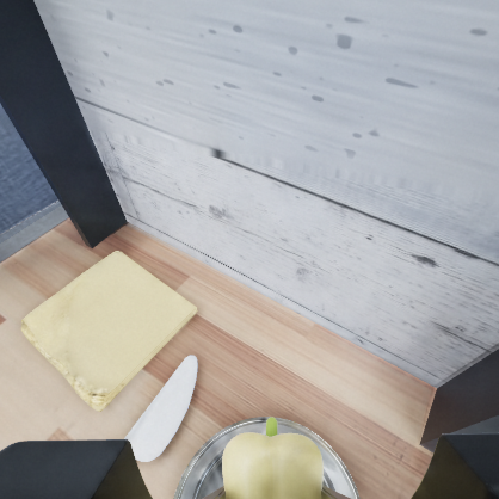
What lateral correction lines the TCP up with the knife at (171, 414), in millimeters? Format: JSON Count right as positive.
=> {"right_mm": -65}
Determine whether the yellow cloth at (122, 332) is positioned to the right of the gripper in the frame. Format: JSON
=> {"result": false}
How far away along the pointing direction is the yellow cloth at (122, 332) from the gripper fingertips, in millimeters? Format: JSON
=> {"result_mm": 117}
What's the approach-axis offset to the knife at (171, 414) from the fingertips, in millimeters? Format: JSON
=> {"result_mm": 67}
